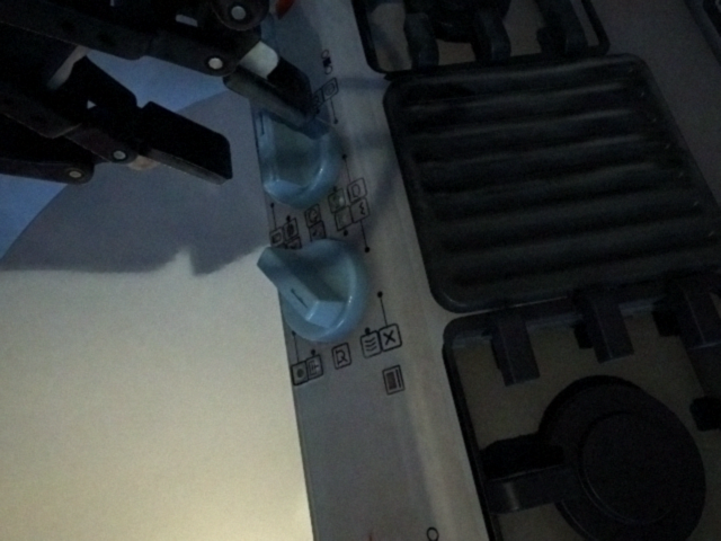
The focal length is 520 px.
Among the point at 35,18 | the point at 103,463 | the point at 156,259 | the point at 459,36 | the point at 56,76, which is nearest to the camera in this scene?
the point at 35,18

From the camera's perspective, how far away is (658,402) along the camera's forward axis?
189mm

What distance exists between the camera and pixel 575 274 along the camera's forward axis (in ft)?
0.62

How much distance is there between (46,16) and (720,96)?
0.874 feet

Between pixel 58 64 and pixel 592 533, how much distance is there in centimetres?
21.6

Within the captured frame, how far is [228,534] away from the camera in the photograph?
0.48 m

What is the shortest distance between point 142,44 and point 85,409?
1.545 ft

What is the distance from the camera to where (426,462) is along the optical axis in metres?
0.17

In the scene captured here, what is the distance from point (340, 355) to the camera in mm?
199

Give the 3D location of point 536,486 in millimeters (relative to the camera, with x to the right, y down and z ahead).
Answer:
(53, 65, 158)

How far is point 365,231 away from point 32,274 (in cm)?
50.1

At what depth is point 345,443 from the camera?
0.19m

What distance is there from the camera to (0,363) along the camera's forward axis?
1.702ft

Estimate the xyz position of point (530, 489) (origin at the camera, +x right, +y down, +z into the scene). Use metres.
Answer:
(0.051, 0.066, 0.157)

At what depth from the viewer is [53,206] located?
58.8cm

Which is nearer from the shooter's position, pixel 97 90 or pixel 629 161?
pixel 97 90

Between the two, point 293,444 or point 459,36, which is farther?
point 293,444

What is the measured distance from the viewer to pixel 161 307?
0.55 metres

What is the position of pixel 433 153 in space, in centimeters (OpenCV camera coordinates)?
(2.9, -4.7, 21.1)

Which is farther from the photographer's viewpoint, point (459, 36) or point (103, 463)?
point (103, 463)

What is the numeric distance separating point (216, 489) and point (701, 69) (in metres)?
0.49

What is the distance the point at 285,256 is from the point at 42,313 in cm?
45.9

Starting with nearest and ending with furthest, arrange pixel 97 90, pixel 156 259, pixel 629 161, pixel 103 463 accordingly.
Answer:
1. pixel 97 90
2. pixel 629 161
3. pixel 103 463
4. pixel 156 259
